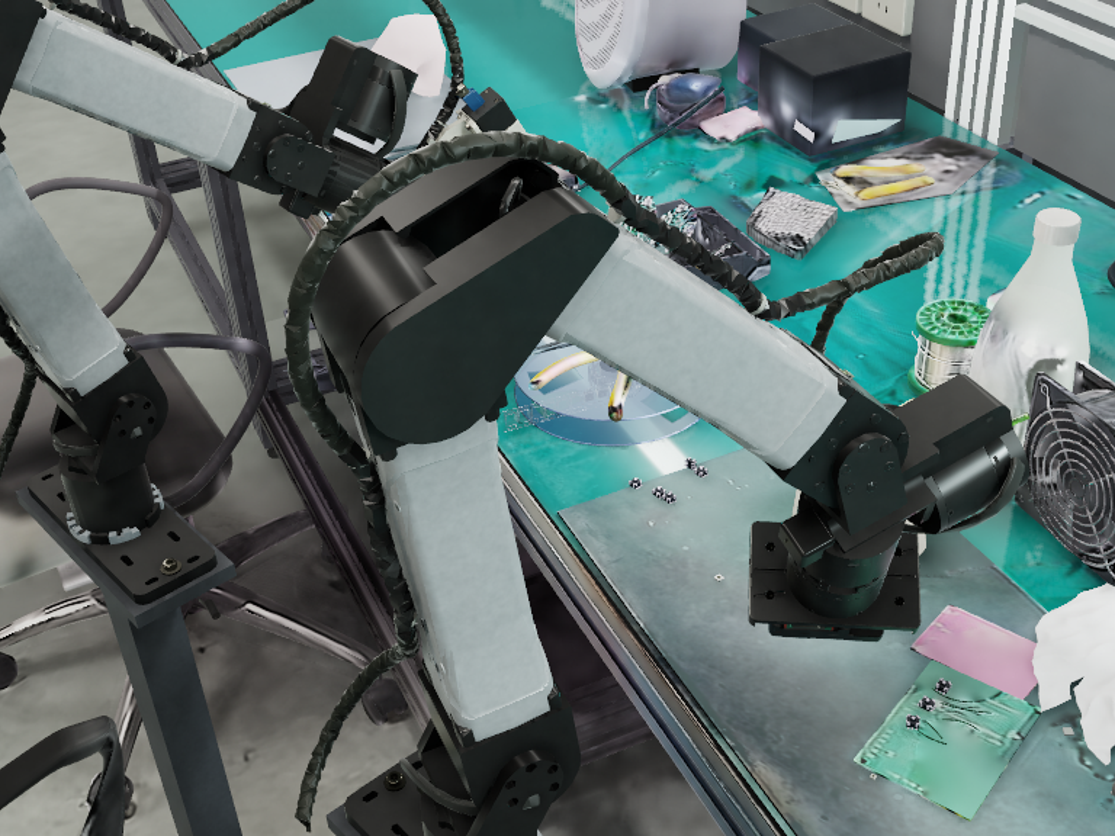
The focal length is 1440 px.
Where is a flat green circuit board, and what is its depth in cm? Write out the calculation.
Location: (980, 742)
Endpoints: (897, 702), (1002, 771)
Span in pixels = sqrt((1002 - 897)^2 + (771 - 702)^2) = 126 px
Actual span: about 7.8 cm
Depth = focal length * actual span / span in pixels = 1440 * 7.8 / 126 = 89.1 cm
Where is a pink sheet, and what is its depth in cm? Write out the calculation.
Location: (992, 646)
Endpoints: (929, 626), (1034, 674)
Span in pixels = sqrt((1034 - 929)^2 + (674 - 626)^2) = 115 px
Actual span: about 7.5 cm
Depth = focal length * actual span / span in pixels = 1440 * 7.5 / 115 = 93.9 cm
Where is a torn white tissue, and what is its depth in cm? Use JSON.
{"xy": [1077, 630], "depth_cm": 95.8}
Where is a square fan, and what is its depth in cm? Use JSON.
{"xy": [1104, 440], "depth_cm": 100.0}
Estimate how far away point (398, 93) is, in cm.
108.6
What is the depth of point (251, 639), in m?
2.252
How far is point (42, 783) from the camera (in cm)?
203.7
